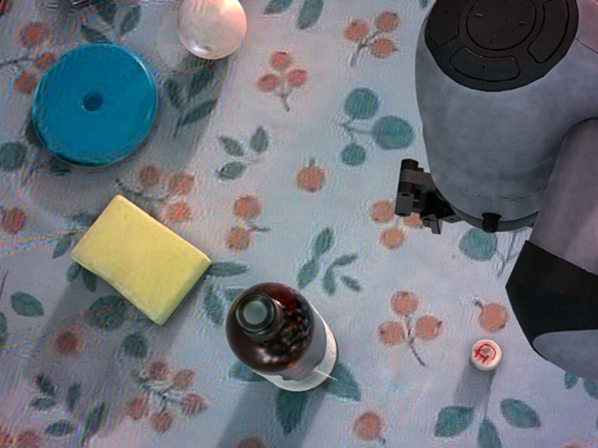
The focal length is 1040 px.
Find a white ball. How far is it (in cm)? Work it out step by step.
Position in the image: (212, 22)
Endpoints: (176, 29), (245, 29)
Size in the image = 245 − 176 = 69 px
Physical size ≈ 6.1 cm
Depth = focal length × physical size / size in the image = 1040 × 6.1 / 69 = 91.9 cm
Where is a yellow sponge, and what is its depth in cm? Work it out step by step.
Position in the image: (144, 281)
Endpoints: (95, 222), (188, 295)
Size in the image = √((188 − 95)² + (295 − 222)²) = 118 px
Physical size ≈ 10.3 cm
Depth = focal length × physical size / size in the image = 1040 × 10.3 / 118 = 90.8 cm
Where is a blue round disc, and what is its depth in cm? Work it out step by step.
Position in the image: (85, 72)
Endpoints: (49, 151), (140, 59)
Size in the image = √((140 − 49)² + (151 − 59)²) = 129 px
Physical size ≈ 11.8 cm
Depth = focal length × physical size / size in the image = 1040 × 11.8 / 129 = 95.1 cm
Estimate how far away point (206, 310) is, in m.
0.889
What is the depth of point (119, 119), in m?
0.934
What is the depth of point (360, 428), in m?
0.841
